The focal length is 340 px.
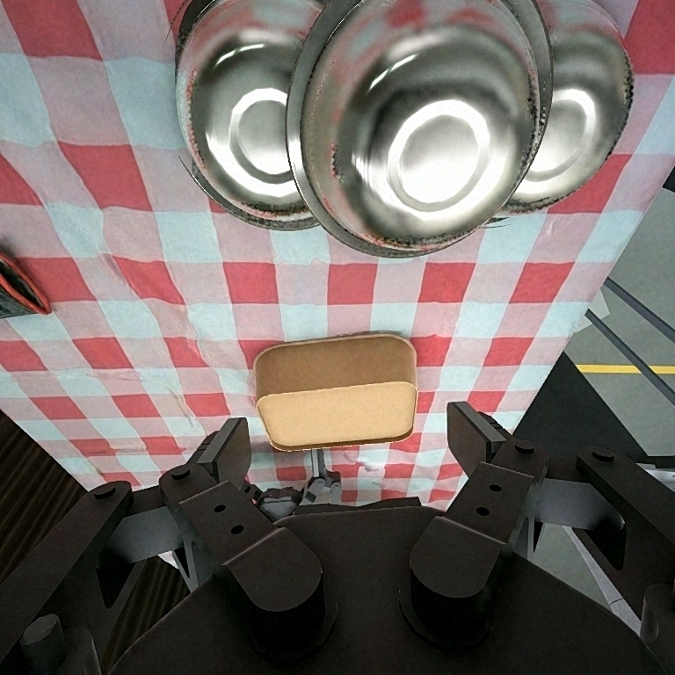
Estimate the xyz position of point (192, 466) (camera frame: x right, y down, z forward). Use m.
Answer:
(-0.044, 0.039, 0.103)

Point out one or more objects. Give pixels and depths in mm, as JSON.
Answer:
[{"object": "steel bowl", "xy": [458, 105], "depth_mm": 129}, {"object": "brown paper box", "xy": [359, 410], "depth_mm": 317}]

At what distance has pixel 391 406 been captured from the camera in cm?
31.6

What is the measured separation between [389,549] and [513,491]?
0.030 metres

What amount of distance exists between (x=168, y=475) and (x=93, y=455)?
441mm

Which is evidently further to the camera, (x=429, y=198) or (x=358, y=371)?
(x=358, y=371)

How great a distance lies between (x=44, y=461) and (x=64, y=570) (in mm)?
696

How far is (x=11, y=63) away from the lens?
0.181 meters

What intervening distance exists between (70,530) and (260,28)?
19.6 centimetres

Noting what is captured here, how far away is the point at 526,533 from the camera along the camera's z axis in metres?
0.077

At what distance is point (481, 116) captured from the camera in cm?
13.1

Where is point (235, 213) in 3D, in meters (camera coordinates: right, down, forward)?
(-0.072, -0.088, 0.238)

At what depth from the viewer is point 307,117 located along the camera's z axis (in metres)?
0.159

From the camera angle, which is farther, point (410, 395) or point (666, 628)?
point (410, 395)

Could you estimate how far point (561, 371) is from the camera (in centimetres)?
65.8

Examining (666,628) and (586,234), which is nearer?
(666,628)

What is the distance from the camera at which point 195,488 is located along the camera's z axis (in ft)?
0.300

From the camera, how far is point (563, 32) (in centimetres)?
15.4
